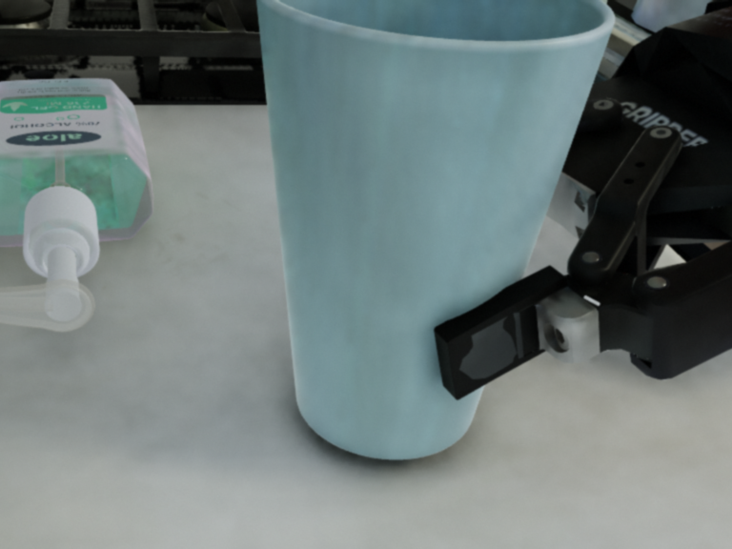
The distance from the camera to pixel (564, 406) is 11.8 inches.
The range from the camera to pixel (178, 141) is 18.3 inches.
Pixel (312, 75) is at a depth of 7.9 inches.
